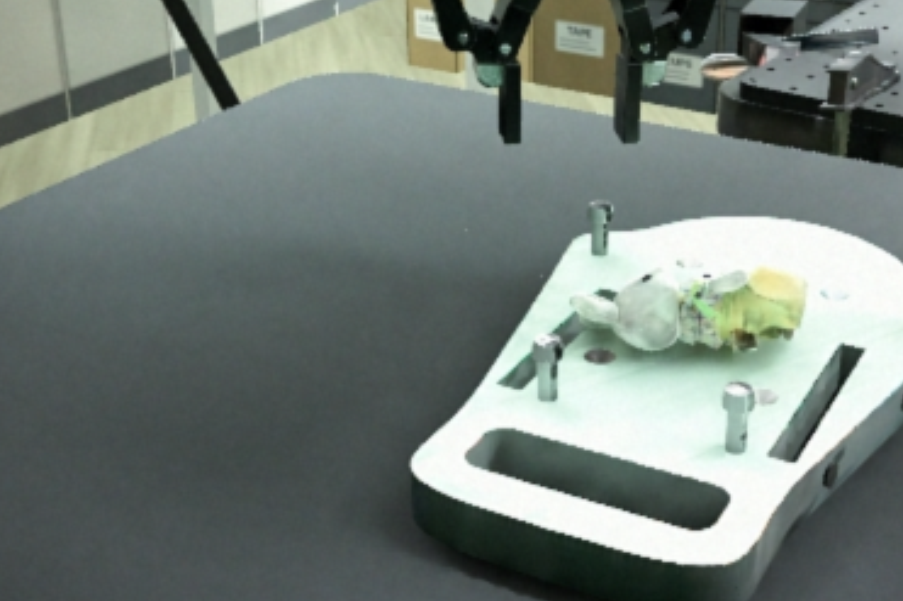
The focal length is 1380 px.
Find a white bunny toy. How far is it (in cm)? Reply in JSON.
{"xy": [748, 293], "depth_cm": 55.3}
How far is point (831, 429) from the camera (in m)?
0.518
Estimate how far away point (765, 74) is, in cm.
95.5
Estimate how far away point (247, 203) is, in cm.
75.6
